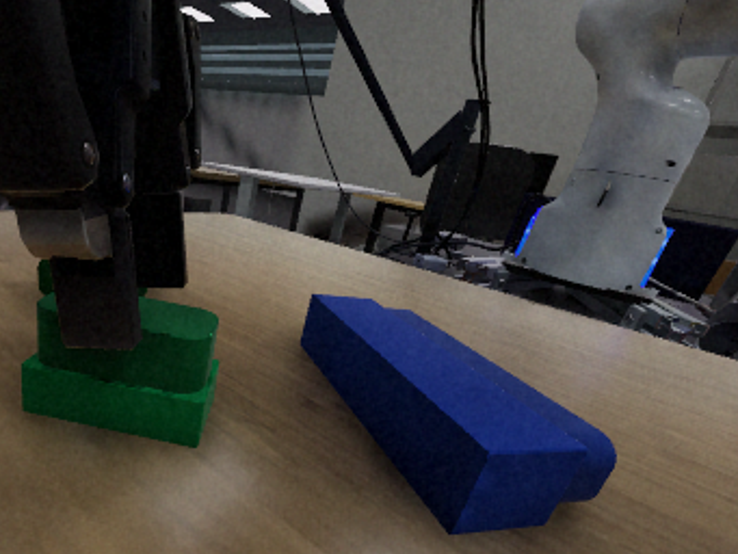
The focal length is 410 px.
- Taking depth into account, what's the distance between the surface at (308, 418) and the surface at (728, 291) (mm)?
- That's roughly 1102 mm.
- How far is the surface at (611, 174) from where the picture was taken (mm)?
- 651 mm, roughly.
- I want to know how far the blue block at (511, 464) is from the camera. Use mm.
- 129 mm.
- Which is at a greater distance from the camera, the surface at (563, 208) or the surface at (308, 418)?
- The surface at (563, 208) is more distant.
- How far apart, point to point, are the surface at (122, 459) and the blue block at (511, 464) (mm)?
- Somewhere around 116 mm.
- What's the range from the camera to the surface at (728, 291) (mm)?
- 1048 mm, roughly.
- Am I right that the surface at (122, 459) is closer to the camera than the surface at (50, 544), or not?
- nope
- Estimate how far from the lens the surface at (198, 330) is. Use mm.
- 121 mm.
